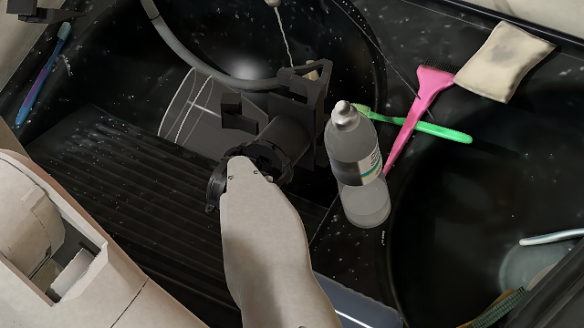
The clear bottle at (352, 161) is at a depth of 1.5 m.
Point (135, 195) is at a depth of 1.8 m.
The Euclidean distance from the grey hose at (248, 83) to the beige sponge at (495, 77) measures 0.4 m.
Between the green brush at (465, 138) and the pink dye brush at (444, 73), the distance is 0.1 m.
The scene depth at the blue toothbrush at (41, 78) is 1.9 m.
The range from the camera to the beige sponge at (495, 77) is 1.7 m.
